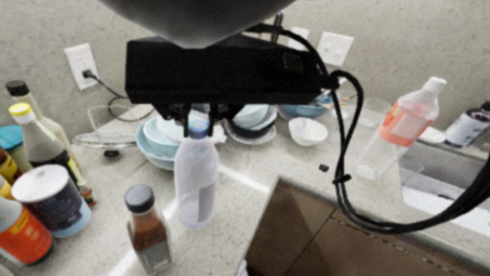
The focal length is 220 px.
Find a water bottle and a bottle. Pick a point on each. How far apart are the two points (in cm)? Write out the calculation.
Water bottle: at (189, 175), depth ≈ 35.4 cm
Bottle: at (145, 227), depth ≈ 33.1 cm
Gap in the image plane ≈ 10.1 cm
Depth gap = 35.4 - 33.1 = 2.3 cm
Distance = √(gap in the image plane² + depth gap²) = √(10.1² + 2.3²) = 10.4 cm
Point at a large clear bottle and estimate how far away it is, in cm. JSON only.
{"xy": [382, 154], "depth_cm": 59.6}
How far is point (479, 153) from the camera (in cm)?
81.0
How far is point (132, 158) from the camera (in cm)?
65.6
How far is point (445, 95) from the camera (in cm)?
84.7
